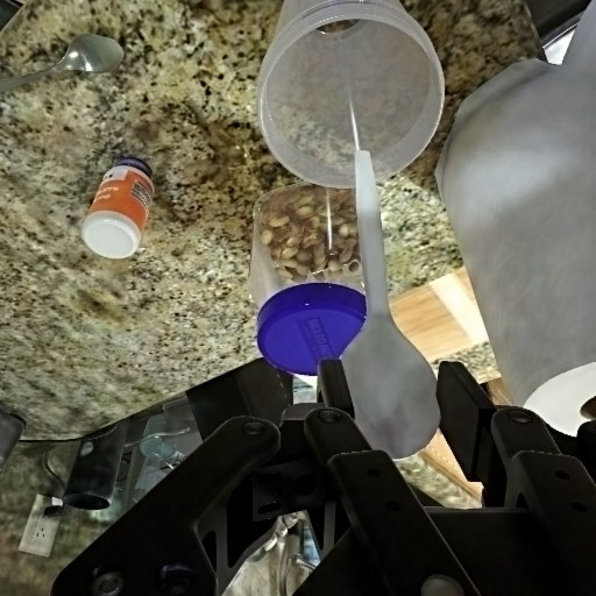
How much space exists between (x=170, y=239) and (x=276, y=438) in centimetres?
51.6

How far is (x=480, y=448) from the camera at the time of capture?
0.134m

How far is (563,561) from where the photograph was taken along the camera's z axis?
76 millimetres

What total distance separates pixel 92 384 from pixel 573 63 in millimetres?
785

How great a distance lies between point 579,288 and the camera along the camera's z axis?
1.047 ft

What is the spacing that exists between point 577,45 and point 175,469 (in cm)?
48.3

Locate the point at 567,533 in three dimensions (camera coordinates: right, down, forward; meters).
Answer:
(0.042, 0.037, 0.080)

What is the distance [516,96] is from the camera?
43.2 centimetres

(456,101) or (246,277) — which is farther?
(246,277)

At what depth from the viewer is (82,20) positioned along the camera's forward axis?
1.370 feet

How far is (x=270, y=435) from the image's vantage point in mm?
114

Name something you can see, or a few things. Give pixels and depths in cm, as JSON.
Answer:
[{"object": "metal spoon", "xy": [104, 49], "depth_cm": 42.6}]

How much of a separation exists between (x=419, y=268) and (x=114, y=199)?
36.8 centimetres

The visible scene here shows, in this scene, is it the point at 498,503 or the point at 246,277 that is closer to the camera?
the point at 498,503

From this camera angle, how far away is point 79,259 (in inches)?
24.53

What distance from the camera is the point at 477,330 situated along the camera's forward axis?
2.865ft

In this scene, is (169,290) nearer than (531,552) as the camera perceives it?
No

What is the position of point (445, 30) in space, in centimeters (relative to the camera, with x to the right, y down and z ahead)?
(12.3, -22.4, 42.4)
